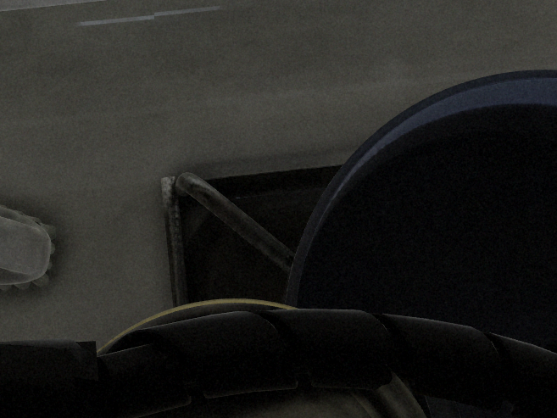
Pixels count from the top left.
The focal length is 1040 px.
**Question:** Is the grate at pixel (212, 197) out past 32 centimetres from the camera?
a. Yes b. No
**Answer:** a. Yes

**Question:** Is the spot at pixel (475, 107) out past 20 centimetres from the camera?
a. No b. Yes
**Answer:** b. Yes

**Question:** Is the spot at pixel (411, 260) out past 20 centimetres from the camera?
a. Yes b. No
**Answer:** a. Yes

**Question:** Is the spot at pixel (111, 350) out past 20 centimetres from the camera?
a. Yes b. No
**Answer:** b. No

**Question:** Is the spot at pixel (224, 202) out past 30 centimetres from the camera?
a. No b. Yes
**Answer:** b. Yes

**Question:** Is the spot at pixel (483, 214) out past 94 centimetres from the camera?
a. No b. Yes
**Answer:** a. No

